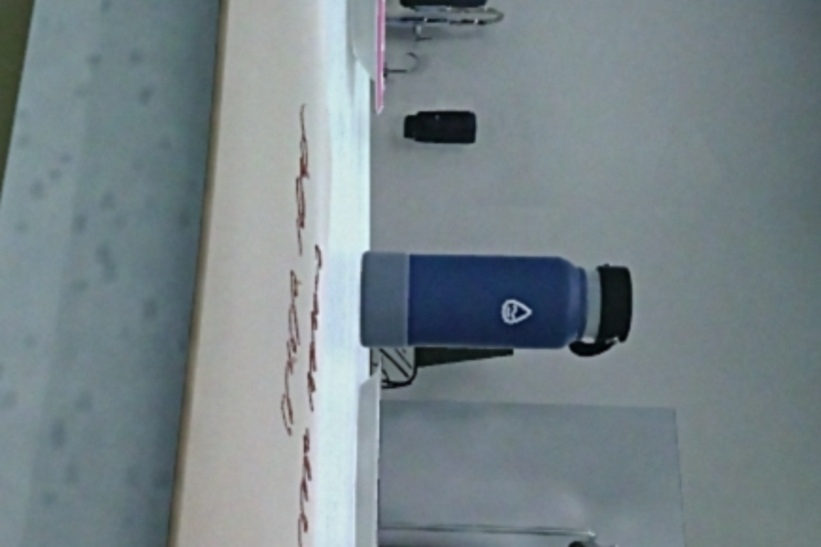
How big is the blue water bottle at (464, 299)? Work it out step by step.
Actual size ≈ 21.5 cm
Opposite edges: (360, 299), (599, 299)
Size in the image = 599 − 360 = 239 px
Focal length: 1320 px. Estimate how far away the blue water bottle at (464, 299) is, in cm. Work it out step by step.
Depth = focal length × actual size ÷ size in the image = 1320 × 21.5 ÷ 239 = 118.7 cm
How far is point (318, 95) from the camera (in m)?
0.293
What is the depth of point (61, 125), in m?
0.197
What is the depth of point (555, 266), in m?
1.198
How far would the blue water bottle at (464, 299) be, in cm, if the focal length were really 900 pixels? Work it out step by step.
Depth = focal length × actual size ÷ size in the image = 900 × 21.5 ÷ 239 = 81.0 cm
